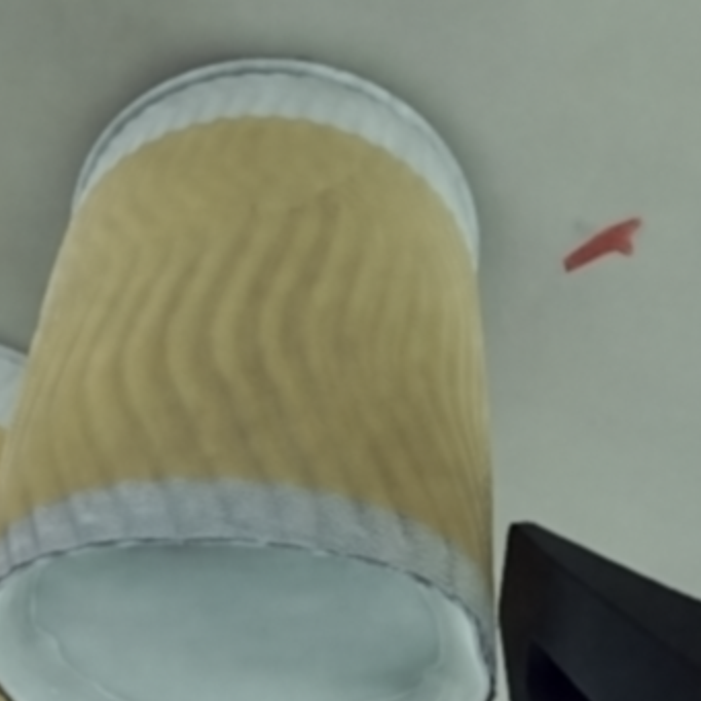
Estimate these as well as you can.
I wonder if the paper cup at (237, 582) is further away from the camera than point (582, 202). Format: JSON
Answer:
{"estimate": false}
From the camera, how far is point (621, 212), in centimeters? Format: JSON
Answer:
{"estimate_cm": 13.7}
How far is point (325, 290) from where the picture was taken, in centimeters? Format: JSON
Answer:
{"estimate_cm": 8.1}
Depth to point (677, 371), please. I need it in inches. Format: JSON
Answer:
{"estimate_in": 6.3}
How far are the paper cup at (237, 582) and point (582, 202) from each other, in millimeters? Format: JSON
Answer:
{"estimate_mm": 93}
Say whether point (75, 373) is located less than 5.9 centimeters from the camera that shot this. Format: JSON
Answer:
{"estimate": false}
